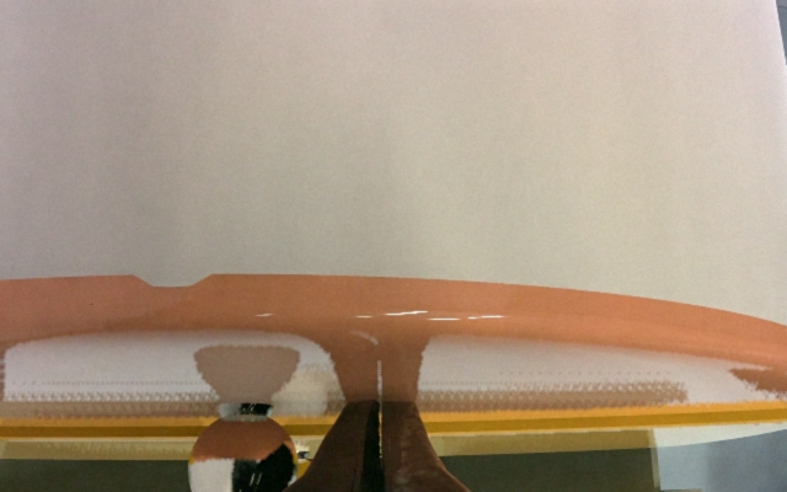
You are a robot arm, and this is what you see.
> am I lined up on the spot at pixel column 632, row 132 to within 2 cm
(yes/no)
no
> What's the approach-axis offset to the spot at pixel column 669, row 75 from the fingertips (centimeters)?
2.1 cm
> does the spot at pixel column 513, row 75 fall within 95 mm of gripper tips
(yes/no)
yes
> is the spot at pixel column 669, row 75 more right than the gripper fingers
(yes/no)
yes
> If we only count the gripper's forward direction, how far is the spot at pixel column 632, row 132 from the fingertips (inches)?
0.4 in
